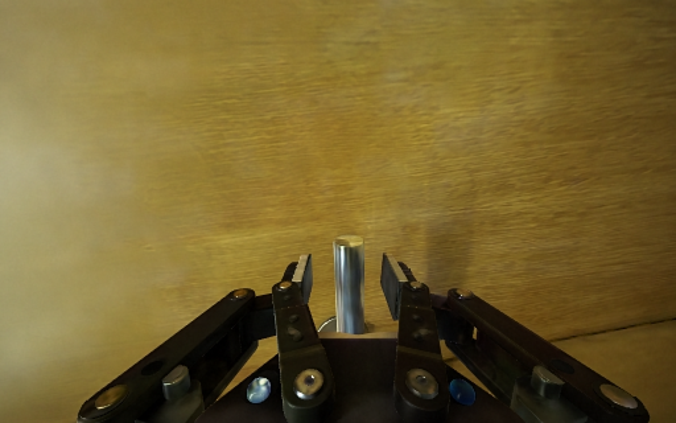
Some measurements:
Pixel [376, 381] is at a depth of 6.3 centimetres.
The camera sees pixel [589, 417] at a depth of 5.9 centimetres.
Between pixel [519, 320] and pixel [394, 113], the one lying at greater depth is pixel [519, 320].
Pixel [573, 336] lies at roughly 25.9 centimetres from the camera.
The distance between the lens and pixel [334, 325] is 21.3 centimetres.
From the viewpoint of this photo, pixel [581, 336] is 25.9 centimetres away.
The 3D distance between pixel [573, 336] and pixel [334, 325] comes to 26.1 centimetres.
